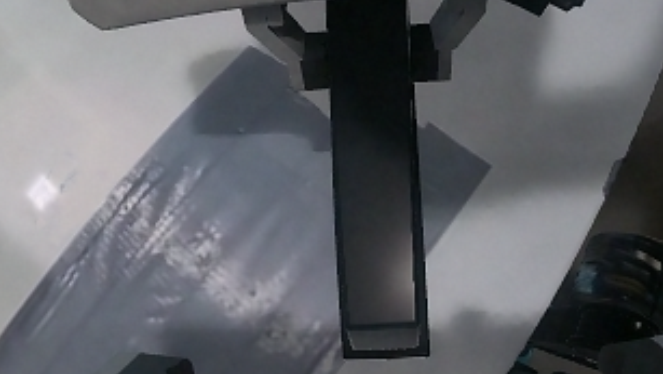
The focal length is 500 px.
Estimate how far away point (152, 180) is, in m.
0.295
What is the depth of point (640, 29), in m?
0.337
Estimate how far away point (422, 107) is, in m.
0.311
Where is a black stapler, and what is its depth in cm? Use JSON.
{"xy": [370, 223], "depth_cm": 16.0}
